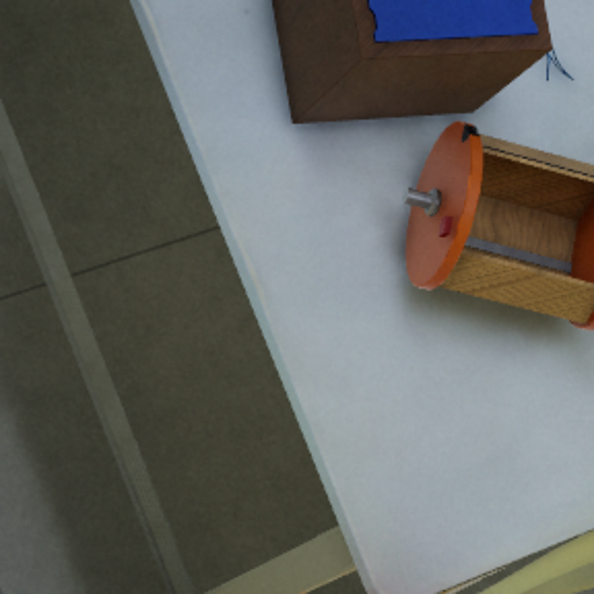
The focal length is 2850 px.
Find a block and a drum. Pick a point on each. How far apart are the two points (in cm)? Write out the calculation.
Block: at (339, 83), depth ≈ 210.5 cm
Drum: at (553, 215), depth ≈ 224.6 cm
Gap in the image plane ≈ 18.5 cm
Depth gap = 224.6 - 210.5 = 14.1 cm
Total distance = sqrt(gap in the image plane^2 + depth gap^2) = sqrt(18.5^2 + 14.1^2) = 23.3 cm
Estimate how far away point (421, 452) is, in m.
2.173
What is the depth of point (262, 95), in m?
2.192
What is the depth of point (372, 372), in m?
2.173
